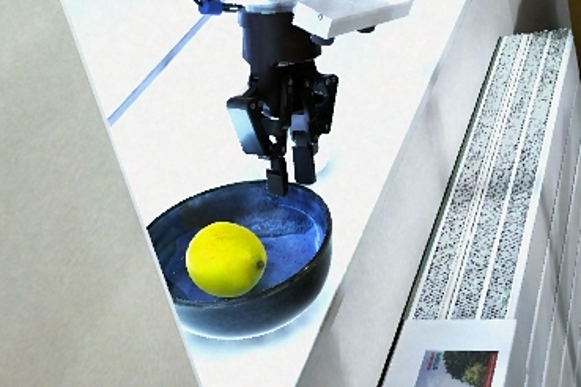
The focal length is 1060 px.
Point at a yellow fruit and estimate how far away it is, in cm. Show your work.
Location: (238, 263)
Opposite edges: (198, 232), (253, 287)
Size in pixels = √((253 − 198)² + (287 − 232)²) = 78 px
Physical size ≈ 6.8 cm
Distance from the camera = focal length × physical size / size in pixels = 1060 × 6.8 / 78 = 92.4 cm
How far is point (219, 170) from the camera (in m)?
1.211
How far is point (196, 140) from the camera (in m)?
1.301
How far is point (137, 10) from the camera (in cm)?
138.8
